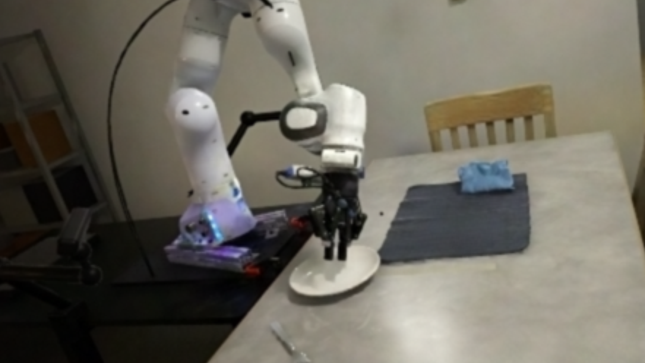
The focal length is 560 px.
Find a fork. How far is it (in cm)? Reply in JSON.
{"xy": [275, 325], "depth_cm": 107.3}
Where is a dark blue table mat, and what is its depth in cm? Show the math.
Position in the image: (445, 214)
Edge pixels: (390, 227), (529, 211)
Size in the image = √((529 - 390)² + (227 - 211)²) = 140 px
Actual size ≈ 32.9 cm
Distance from the camera = focal length · actual size / size in the image = 560 · 32.9 / 140 = 131.6 cm
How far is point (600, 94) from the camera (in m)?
2.429
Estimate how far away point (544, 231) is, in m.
1.183
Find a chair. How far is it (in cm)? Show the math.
Position in the image: (495, 103)
Edge pixels: (427, 126), (554, 108)
Size in the image = √((554 - 427)² + (126 - 108)²) = 128 px
Actual size ≈ 41.8 cm
Distance from the camera = focal length · actual size / size in the image = 560 · 41.8 / 128 = 182.9 cm
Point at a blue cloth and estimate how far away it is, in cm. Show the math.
Position in the image: (490, 179)
Edge pixels: (459, 179), (510, 174)
Size in the image = √((510 - 459)² + (179 - 174)²) = 51 px
Actual size ≈ 12.8 cm
Distance from the camera = focal length · actual size / size in the image = 560 · 12.8 / 51 = 140.5 cm
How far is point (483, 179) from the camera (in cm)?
143.7
